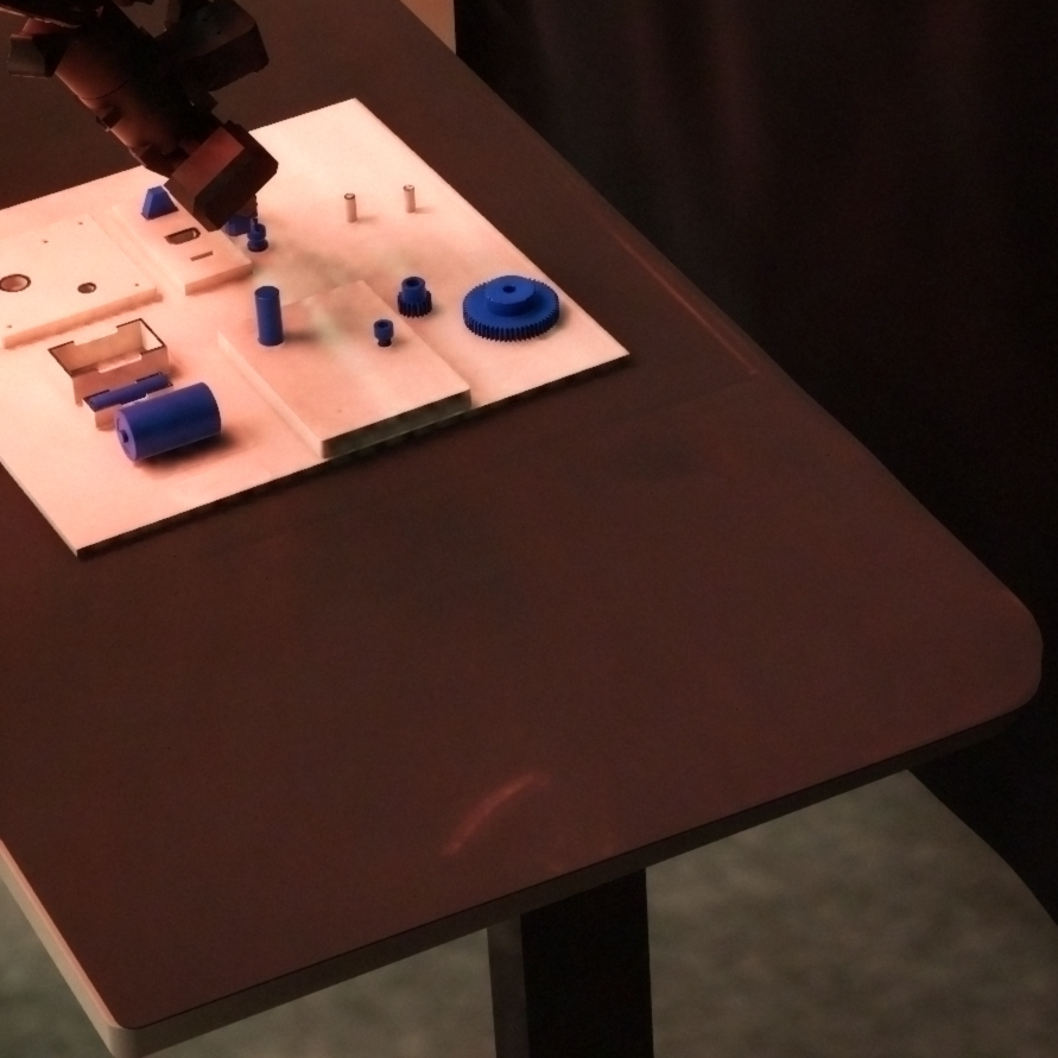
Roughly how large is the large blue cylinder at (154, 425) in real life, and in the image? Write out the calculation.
True size ≈ 6.4 cm
Edges: (118, 438), (217, 405)
Apparent size = √((217 − 118)² + (438 − 405)²) = 104 px
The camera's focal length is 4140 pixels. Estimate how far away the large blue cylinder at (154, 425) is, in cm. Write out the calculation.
Distance from the camera = focal length × true size / apparent size = 4140 × 6.4 / 104 = 254.8 cm
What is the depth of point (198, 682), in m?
2.38
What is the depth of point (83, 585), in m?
2.46
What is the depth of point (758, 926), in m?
3.32
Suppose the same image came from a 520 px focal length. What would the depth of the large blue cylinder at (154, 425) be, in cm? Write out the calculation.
Distance from the camera = focal length × true size / apparent size = 520 × 6.4 / 104 = 32.0 cm
